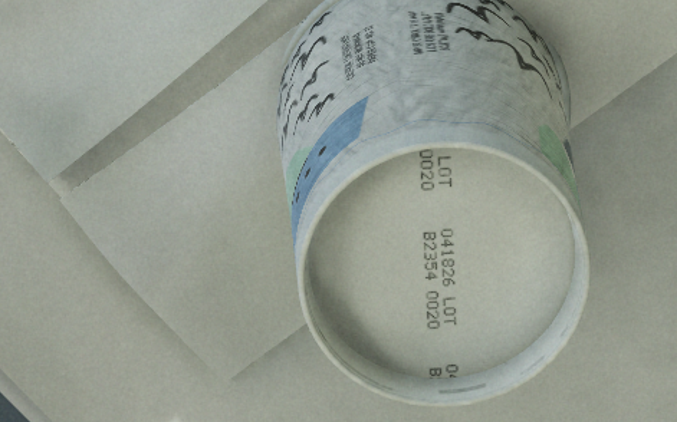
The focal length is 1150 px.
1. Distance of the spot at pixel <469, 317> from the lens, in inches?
9.7in
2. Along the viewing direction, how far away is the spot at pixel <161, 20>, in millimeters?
329mm
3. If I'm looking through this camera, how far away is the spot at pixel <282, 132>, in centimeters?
30.7cm
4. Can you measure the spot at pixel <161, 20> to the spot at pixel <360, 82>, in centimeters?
8.9cm
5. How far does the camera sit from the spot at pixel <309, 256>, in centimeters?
24.1cm
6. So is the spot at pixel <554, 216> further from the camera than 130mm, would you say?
yep
